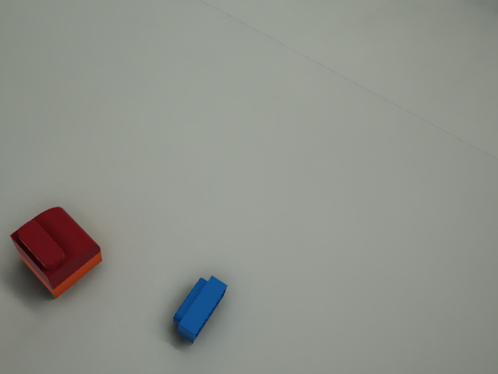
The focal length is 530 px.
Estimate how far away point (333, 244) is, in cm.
31.1
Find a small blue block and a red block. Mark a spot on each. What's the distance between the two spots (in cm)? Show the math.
Small blue block: at (207, 298), depth ≈ 26.9 cm
Red block: at (42, 239), depth ≈ 25.7 cm
Offset across the image ≈ 8.7 cm
Depth offset = 26.9 − 25.7 = 1.2 cm
Straight-line distance = √(offset across the image² + depth offset²) = √(8.7² + 1.2²) = 8.8 cm
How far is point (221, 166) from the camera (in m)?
0.33
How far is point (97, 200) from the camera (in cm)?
31.0
